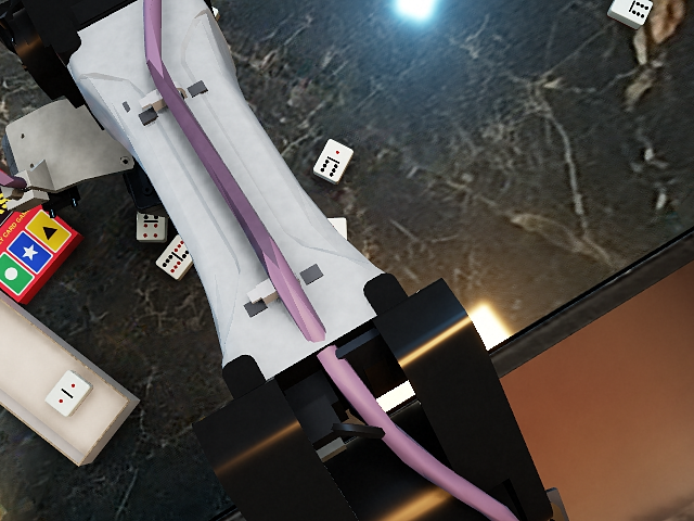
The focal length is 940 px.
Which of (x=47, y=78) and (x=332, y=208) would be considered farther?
(x=332, y=208)

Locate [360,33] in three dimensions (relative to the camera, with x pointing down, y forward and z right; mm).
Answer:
(-184, 761, 11)

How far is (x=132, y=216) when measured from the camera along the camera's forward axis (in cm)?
73.4

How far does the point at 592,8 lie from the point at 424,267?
0.257 m

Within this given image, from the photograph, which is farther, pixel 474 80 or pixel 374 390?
pixel 474 80

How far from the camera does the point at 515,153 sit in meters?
0.749

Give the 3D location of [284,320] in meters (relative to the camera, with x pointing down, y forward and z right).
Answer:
(0.019, 0.301, -0.020)

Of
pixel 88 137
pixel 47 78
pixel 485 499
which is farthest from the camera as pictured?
pixel 88 137

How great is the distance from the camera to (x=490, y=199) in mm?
743

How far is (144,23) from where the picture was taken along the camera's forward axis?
0.360 meters

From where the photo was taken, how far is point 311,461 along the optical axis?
0.285 meters

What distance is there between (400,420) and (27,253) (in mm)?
449

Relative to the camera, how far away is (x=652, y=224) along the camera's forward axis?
74.3 centimetres

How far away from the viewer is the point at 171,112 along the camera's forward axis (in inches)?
13.26

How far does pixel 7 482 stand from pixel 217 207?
0.468 metres

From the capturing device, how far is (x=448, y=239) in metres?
0.738

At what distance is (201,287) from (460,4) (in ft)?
1.018
